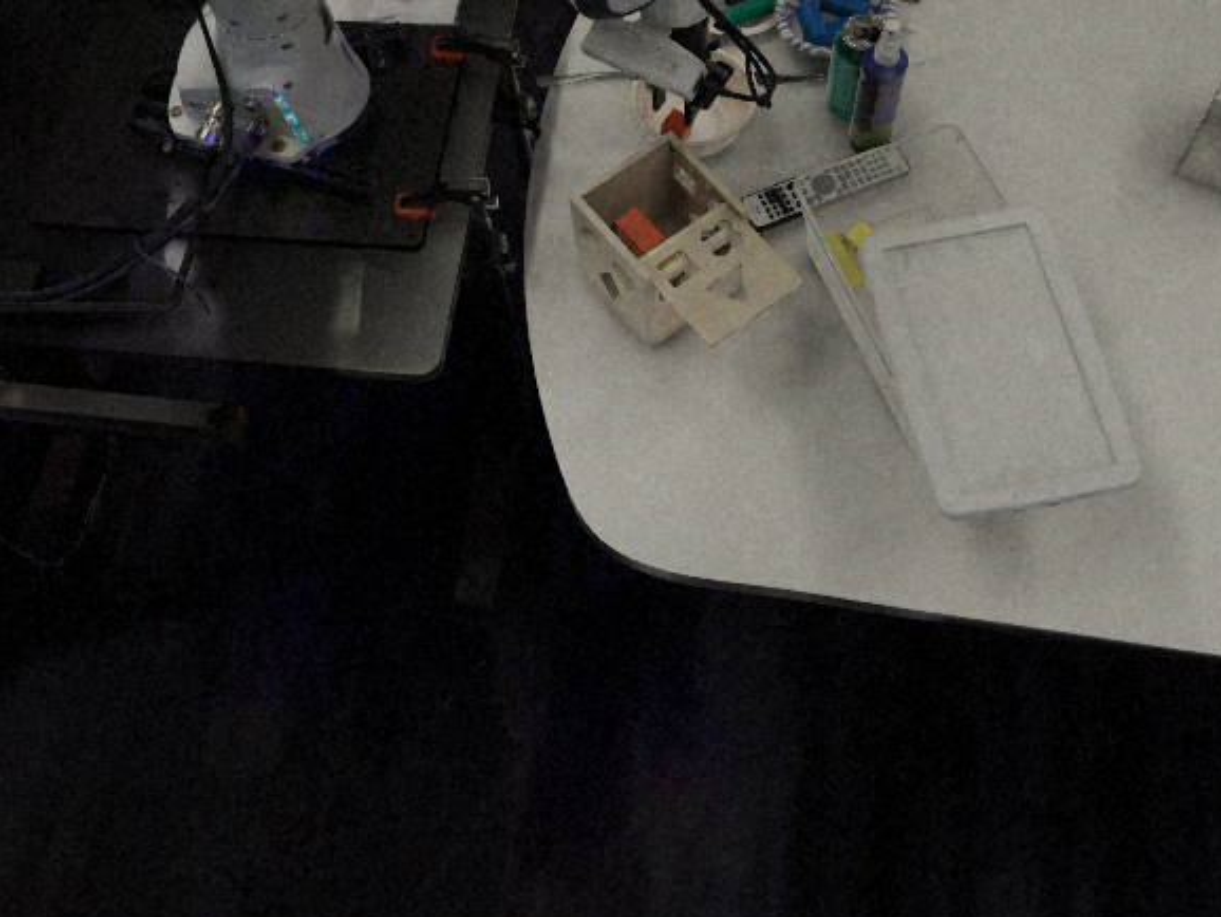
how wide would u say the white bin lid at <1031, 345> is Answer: 0.21 m
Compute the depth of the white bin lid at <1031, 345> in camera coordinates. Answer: 1.25 m
